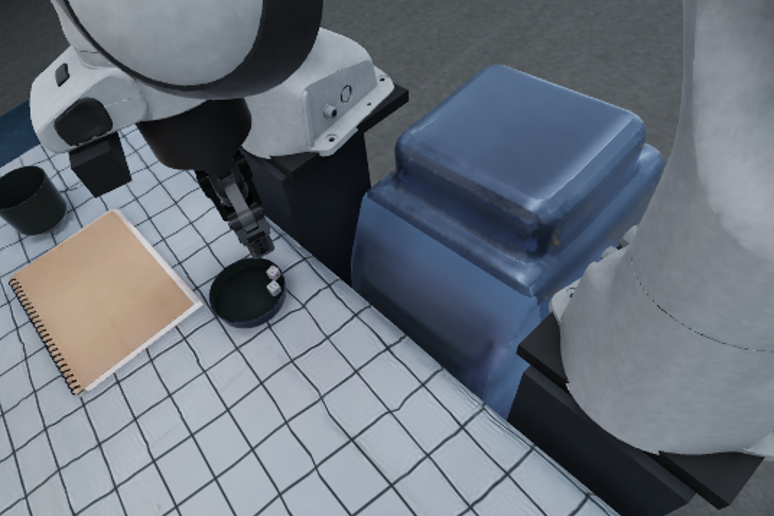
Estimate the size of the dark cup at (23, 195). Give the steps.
True size ~ 9.3 cm
Opposite edges: (3, 175), (56, 228)
Size in pixels = sqrt((56 - 3)**2 + (228 - 175)**2) = 75 px
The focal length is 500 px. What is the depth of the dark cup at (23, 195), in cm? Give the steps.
Depth = focal length * true size / size in pixels = 500 * 9.3 / 75 = 62.0 cm
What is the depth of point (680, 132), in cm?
24.4
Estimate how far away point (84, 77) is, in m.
0.28
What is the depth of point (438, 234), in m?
0.60
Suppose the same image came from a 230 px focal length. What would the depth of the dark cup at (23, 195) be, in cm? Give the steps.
Depth = focal length * true size / size in pixels = 230 * 9.3 / 75 = 28.5 cm
